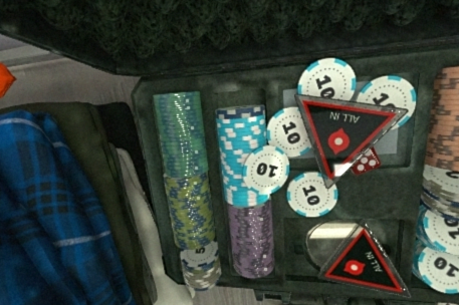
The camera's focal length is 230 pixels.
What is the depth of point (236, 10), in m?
0.12
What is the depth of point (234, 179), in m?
0.18
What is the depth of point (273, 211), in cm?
19.9
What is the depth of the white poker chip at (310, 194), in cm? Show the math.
Physical size ≈ 3.9 cm
Opposite edges: (287, 194), (337, 194)
Apparent size = 337 - 287 = 50 px
Depth = focal length * physical size / apparent size = 230 * 3.9 / 50 = 17.9 cm
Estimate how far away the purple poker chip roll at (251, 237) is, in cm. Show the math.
Physical size ≈ 3.7 cm
Opposite edges: (231, 239), (273, 235)
Apparent size = sqrt((273 - 231)^2 + (239 - 235)^2) = 42 px
Depth = focal length * physical size / apparent size = 230 * 3.7 / 42 = 20.3 cm
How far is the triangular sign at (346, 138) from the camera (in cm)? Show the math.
Physical size ≈ 5.1 cm
Opposite edges: (341, 177), (351, 101)
Apparent size = sqrt((351 - 341)^2 + (177 - 101)^2) = 77 px
Depth = focal length * physical size / apparent size = 230 * 5.1 / 77 = 15.2 cm
